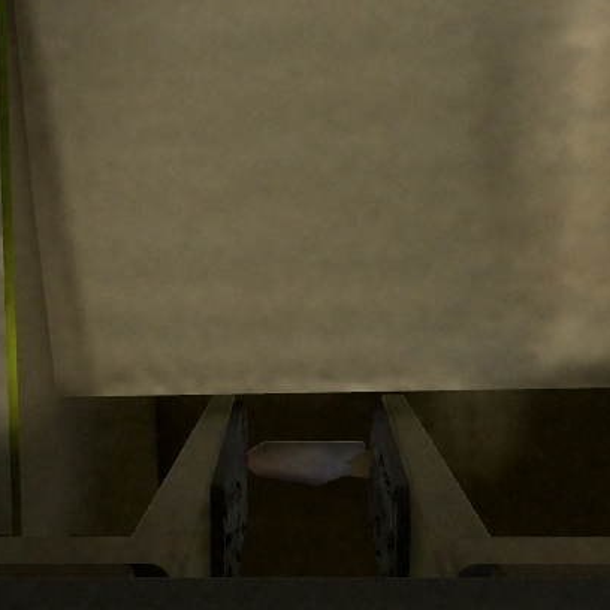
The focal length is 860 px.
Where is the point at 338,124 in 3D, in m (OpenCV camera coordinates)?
(0.005, -0.028, 0.136)

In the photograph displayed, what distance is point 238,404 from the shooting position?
0.533 feet

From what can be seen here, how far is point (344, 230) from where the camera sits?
0.468 ft

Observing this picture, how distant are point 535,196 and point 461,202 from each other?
12 millimetres

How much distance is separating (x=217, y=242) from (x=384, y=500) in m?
0.05

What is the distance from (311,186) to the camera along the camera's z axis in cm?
14.0

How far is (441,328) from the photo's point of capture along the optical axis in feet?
0.49

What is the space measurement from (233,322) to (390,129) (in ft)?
0.14

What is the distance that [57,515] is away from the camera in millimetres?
158

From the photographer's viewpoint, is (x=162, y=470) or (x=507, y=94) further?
(x=162, y=470)

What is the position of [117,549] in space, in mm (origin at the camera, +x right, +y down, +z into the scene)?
(-19, 25, 89)

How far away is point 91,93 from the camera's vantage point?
134 mm

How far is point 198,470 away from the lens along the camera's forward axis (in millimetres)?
128

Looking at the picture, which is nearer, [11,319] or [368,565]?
[11,319]

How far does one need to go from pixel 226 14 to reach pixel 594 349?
0.08m

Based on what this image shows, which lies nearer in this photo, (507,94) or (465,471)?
(507,94)

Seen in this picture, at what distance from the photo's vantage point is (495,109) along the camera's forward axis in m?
0.13

